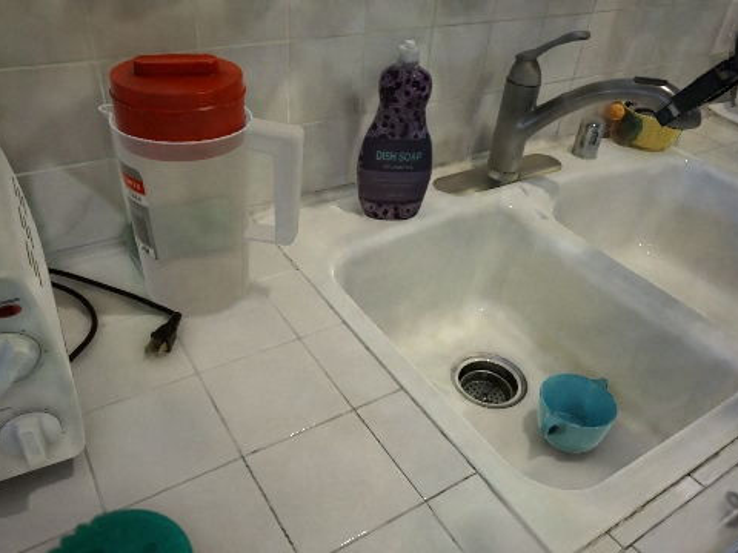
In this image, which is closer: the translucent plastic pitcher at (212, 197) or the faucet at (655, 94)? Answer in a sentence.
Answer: The translucent plastic pitcher is in front.
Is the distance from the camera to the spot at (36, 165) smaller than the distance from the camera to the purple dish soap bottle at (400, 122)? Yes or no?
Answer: yes
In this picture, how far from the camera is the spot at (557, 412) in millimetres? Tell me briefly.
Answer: Somewhere near 850 millimeters.
